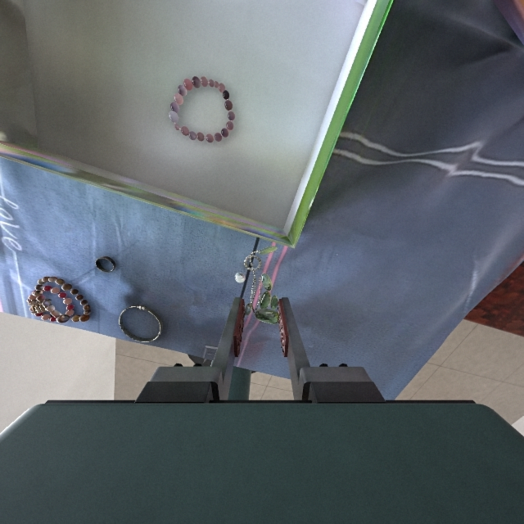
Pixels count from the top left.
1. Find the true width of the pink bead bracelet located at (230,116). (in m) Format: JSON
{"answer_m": 0.059}
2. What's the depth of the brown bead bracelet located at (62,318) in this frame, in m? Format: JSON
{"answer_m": 0.234}
